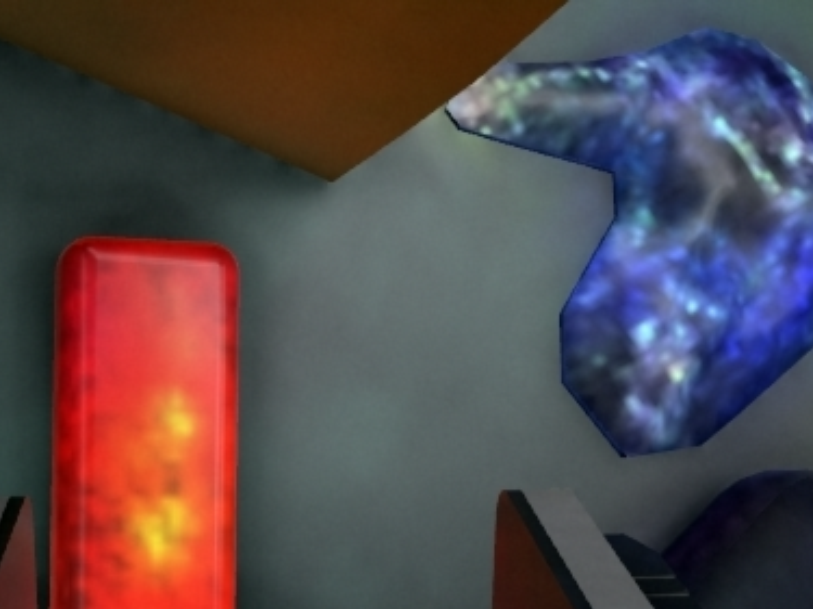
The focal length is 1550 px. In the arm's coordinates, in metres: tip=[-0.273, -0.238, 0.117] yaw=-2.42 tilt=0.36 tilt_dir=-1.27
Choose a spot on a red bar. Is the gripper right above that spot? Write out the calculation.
Red bar: at (152, 512)
Spot straight below the gripper: (196, 562)
Gap right in the picture ~ -0.005 m
Gap up in the picture ~ 0.006 m
Picture right, in the arm's axes = (cos(yaw), sin(yaw)) = (cos(-2.42), sin(-2.42)) = (-0.751, -0.661)
Picture up, in the arm's axes = (-sin(yaw), cos(yaw)) = (0.661, -0.751)
Move = gap right * picture right + gap up * picture up = -0.005 * (-0.751, -0.661) + 0.006 * (0.661, -0.751) = (0.008, -0.001) m
Goal = tip + move = (-0.273, -0.238) + (0.008, -0.001) = (-0.265, -0.239) m
Length of the move = sqrt(0.008**2 + (-0.001)**2) = 0.008 m
Lined up (within 0.02 m)? 0.008 < 0.02, so yes
